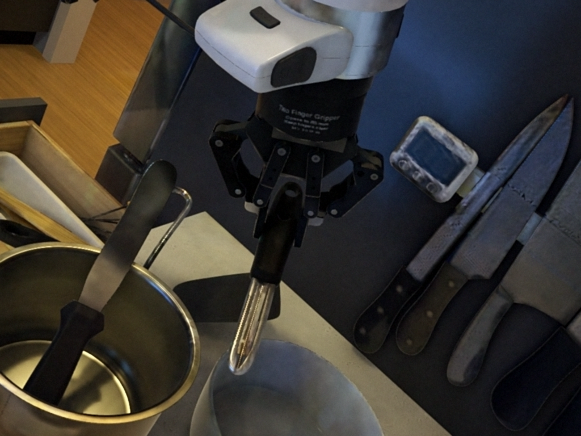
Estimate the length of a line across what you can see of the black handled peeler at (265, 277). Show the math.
Actual size: about 2.6 cm
Opposite edges: (249, 273), (280, 282)
Apparent size = sqrt((280 - 249)^2 + (282 - 273)^2) = 32 px
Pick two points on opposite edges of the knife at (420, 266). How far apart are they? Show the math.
Actual size: about 32.6 cm
Opposite edges: (358, 347), (531, 122)
Apparent size = sqrt((531 - 358)^2 + (347 - 122)^2) = 284 px
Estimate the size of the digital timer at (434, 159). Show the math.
Actual size: about 7.9 cm
Opposite edges: (403, 136), (463, 182)
Apparent size = sqrt((463 - 403)^2 + (182 - 136)^2) = 76 px
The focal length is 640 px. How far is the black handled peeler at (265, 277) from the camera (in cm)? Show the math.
Distance = focal length * actual size / apparent size = 640 * 2.6 / 32 = 52.0 cm
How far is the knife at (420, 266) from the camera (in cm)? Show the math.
Distance = focal length * actual size / apparent size = 640 * 32.6 / 284 = 73.5 cm
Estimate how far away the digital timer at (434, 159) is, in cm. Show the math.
Distance = focal length * actual size / apparent size = 640 * 7.9 / 76 = 66.5 cm
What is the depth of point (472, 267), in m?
0.696
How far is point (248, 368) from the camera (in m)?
0.470
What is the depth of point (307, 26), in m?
0.375
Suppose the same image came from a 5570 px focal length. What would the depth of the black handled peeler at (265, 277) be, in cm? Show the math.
Distance = focal length * actual size / apparent size = 5570 * 2.6 / 32 = 452.6 cm
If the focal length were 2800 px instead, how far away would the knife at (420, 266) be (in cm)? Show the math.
Distance = focal length * actual size / apparent size = 2800 * 32.6 / 284 = 321.4 cm
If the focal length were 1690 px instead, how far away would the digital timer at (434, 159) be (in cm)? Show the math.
Distance = focal length * actual size / apparent size = 1690 * 7.9 / 76 = 175.7 cm
